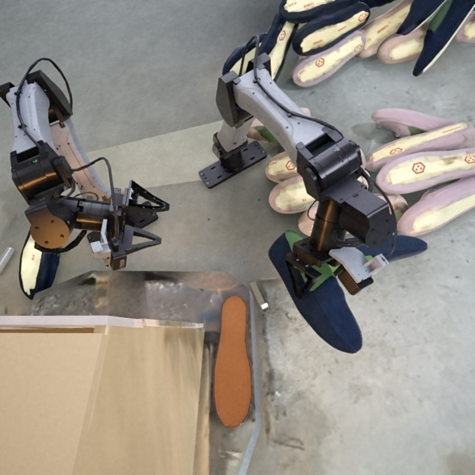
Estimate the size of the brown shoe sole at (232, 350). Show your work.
Real size ≈ 25.4 cm
Opposite edges: (232, 296), (232, 428)
Size in pixels = 428 − 296 = 132 px
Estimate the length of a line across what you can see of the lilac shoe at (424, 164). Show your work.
Real size ≈ 8.4 cm
Opposite edges: (422, 152), (430, 186)
Size in pixels = √((430 − 422)² + (186 − 152)²) = 35 px
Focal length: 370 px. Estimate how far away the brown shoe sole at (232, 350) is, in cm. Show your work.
Depth = focal length × real size ÷ size in pixels = 370 × 25.4 ÷ 132 = 71.2 cm
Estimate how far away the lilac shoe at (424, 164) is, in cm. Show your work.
Depth = focal length × real size ÷ size in pixels = 370 × 8.4 ÷ 35 = 88.8 cm
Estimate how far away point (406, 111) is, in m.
0.962
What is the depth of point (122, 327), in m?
0.389
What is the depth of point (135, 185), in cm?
67.4
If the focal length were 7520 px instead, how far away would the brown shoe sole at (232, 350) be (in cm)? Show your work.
Depth = focal length × real size ÷ size in pixels = 7520 × 25.4 ÷ 132 = 1447.0 cm
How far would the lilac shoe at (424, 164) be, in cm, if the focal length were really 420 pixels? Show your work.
Depth = focal length × real size ÷ size in pixels = 420 × 8.4 ÷ 35 = 100.8 cm
